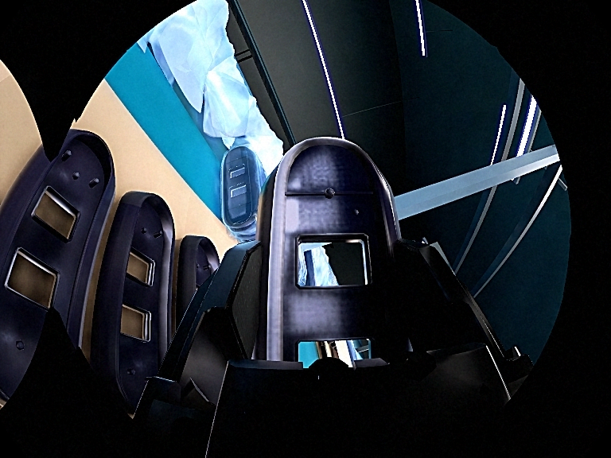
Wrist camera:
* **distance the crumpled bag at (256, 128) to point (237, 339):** 55.7 cm
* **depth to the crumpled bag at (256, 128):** 54.2 cm
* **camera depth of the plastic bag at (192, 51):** 28.1 cm
